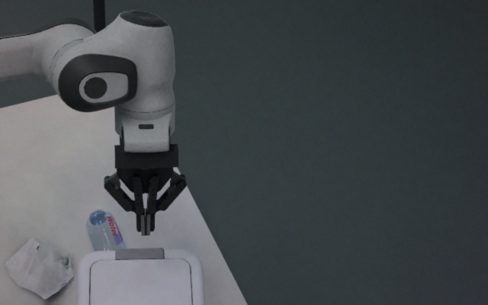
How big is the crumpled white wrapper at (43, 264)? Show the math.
Actual span ≈ 9.9 cm
Edge pixels: (21, 286), (59, 251)
Span in the image = √((59 − 21)² + (286 − 251)²) = 52 px
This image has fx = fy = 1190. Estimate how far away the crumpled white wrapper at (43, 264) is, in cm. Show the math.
Depth = focal length × actual span ÷ span in the image = 1190 × 9.9 ÷ 52 = 226.6 cm
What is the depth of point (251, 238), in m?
3.275
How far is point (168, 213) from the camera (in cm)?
233.9
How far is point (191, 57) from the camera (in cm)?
376.6
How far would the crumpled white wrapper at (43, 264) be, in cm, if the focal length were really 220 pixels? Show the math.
Depth = focal length × actual span ÷ span in the image = 220 × 9.9 ÷ 52 = 41.9 cm
